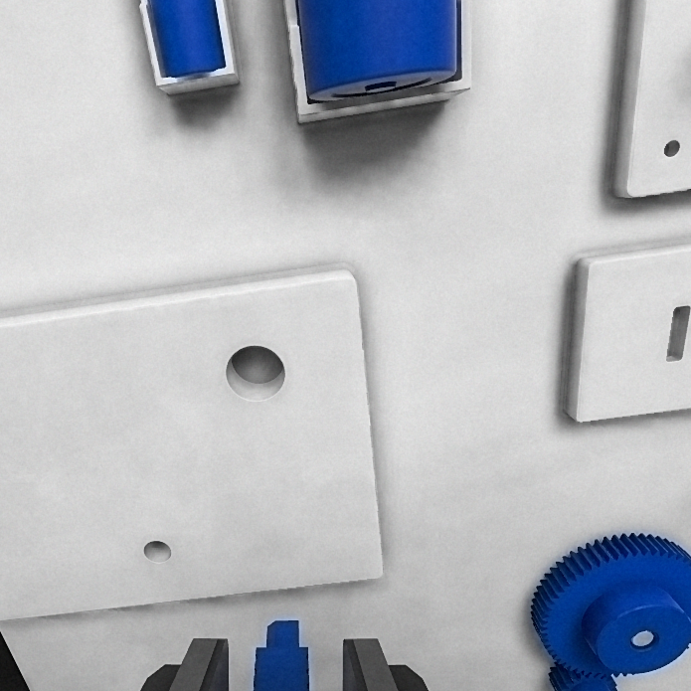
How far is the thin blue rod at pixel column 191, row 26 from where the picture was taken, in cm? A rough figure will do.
12

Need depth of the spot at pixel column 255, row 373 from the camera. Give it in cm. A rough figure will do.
16

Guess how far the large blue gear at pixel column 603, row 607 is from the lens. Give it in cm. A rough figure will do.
19

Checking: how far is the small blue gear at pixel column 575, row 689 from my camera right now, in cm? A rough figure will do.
20

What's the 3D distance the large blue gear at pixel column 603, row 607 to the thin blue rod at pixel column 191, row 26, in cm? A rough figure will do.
22

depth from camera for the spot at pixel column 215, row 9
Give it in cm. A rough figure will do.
13

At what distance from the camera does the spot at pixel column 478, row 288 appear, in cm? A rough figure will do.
16

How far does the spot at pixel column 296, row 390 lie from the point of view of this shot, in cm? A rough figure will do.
15

